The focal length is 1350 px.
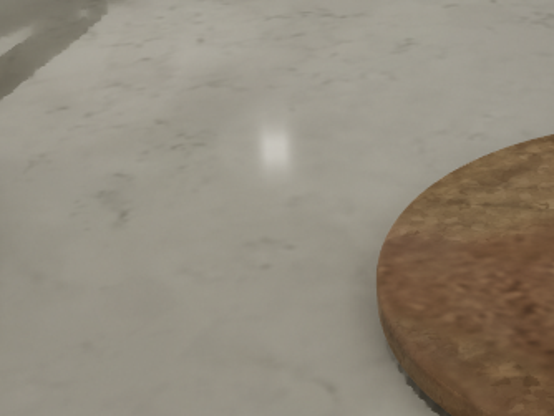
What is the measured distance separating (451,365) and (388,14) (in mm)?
280

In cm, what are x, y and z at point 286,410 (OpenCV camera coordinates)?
(0.3, 5.6, 37.2)

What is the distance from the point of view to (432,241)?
1.385 feet

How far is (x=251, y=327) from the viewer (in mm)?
409

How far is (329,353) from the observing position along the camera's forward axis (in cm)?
39.4

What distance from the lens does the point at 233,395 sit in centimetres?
38.0

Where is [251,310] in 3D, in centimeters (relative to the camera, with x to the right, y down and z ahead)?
(-0.8, 3.2, 41.6)

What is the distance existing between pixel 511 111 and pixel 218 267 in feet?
0.48

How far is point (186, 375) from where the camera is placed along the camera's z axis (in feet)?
1.28

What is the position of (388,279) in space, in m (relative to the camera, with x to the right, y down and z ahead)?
(0.034, 0.021, 0.405)

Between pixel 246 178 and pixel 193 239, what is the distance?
44 mm

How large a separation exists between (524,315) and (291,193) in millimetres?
121

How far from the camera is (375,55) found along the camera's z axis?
1.888 feet

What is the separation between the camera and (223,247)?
0.45m

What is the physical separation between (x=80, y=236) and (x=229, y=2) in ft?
0.70

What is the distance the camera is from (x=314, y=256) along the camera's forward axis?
1.446 feet

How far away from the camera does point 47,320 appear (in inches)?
16.58

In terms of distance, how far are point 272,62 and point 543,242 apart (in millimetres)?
198

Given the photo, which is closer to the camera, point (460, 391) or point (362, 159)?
point (460, 391)
